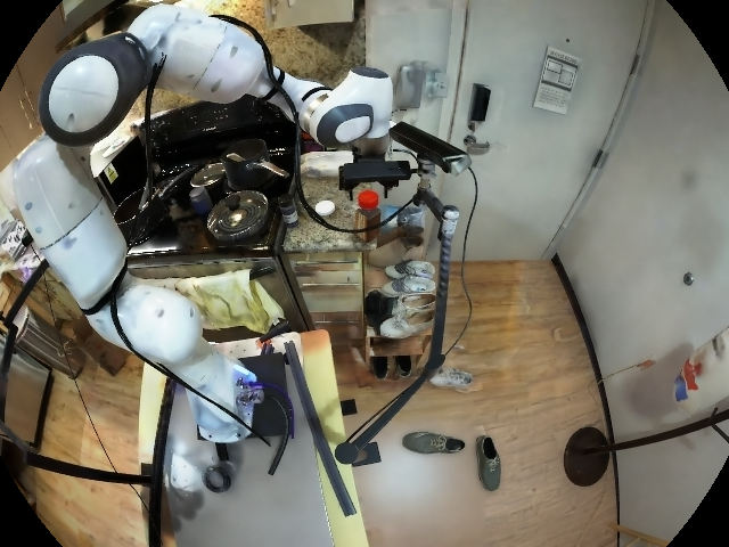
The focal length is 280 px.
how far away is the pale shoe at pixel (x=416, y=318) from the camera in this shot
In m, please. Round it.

~1.10 metres

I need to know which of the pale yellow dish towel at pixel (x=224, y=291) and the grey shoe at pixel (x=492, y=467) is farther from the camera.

the grey shoe

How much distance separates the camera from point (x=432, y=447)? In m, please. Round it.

~1.12 metres

